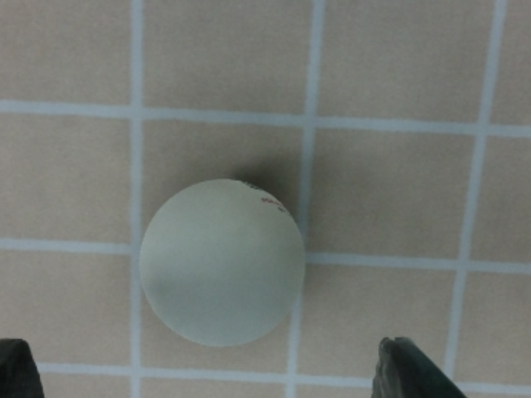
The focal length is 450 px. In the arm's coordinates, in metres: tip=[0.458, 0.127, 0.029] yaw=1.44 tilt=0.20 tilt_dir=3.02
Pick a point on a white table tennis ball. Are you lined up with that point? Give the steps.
White table tennis ball: pixel (222, 259)
Going straight down, the gripper lands at: (219, 337)
Offset right in the image: about 0.001 m
Offset up in the image: about 0.018 m
Image right, in the arm's axes = (cos(yaw), sin(yaw)) = (cos(1.44), sin(1.44)) = (0.130, 0.991)
Image up, in the arm's axes = (-sin(yaw), cos(yaw)) = (-0.991, 0.130)
Move = offset right * image right + offset up * image up = 0.001 * (0.130, 0.991) + 0.018 * (-0.991, 0.130) = (-0.018, 0.003) m
Goal = tip + move = (0.458, 0.127) + (-0.018, 0.003) = (0.440, 0.130) m
Length of the move = sqrt((-0.018)^2 + 0.003^2) = 0.018 m
Lined up (within 0.02 m)? 0.018 < 0.02, so yes
